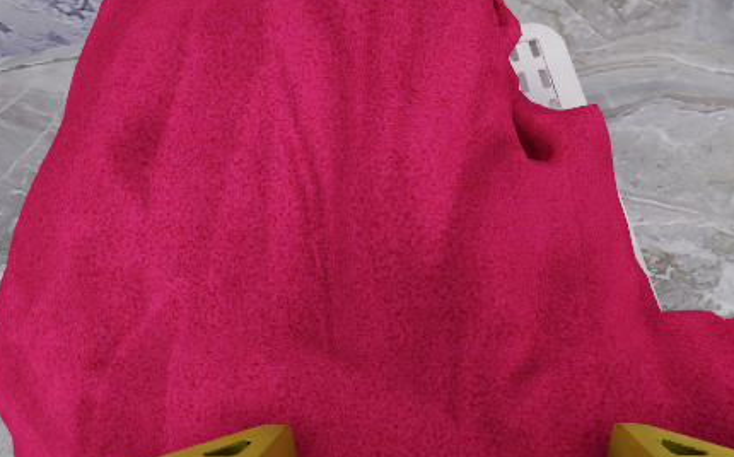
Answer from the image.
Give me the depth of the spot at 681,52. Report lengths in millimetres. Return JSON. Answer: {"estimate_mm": 288}
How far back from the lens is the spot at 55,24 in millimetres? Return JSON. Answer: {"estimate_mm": 366}
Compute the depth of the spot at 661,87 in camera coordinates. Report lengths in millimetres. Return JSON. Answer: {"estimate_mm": 284}
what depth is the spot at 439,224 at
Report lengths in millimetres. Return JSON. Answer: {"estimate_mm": 87}
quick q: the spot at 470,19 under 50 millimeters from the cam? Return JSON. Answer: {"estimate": false}
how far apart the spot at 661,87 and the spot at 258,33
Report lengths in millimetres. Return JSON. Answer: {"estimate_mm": 282}
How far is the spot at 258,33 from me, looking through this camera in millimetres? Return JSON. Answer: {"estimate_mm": 110}
